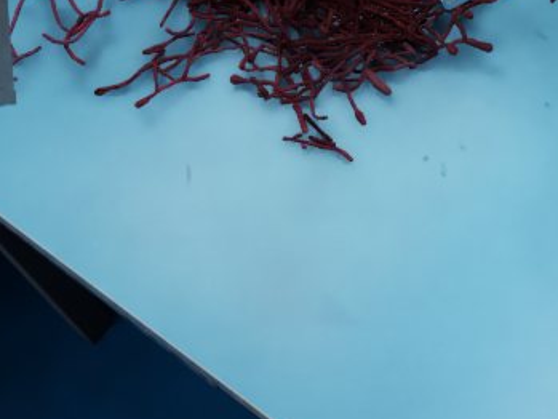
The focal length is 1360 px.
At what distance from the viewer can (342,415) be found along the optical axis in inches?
29.06

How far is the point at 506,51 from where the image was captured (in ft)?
2.68

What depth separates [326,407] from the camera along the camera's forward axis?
742 mm

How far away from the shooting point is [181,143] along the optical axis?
0.83 metres

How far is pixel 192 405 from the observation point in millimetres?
1549

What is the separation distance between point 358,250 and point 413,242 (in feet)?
0.10

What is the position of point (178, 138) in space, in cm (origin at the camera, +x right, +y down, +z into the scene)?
(-6.0, -4.3, 83.2)

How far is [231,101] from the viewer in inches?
32.94

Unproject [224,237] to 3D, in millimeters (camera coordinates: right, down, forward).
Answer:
(-31, 16, 798)

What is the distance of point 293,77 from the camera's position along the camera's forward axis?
0.84 metres

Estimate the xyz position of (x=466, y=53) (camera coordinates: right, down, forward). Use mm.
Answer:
(113, -94, 820)

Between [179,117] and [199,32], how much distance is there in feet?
0.19

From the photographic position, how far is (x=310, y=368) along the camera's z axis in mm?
753

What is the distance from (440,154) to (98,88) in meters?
0.22

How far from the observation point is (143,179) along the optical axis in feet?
2.71
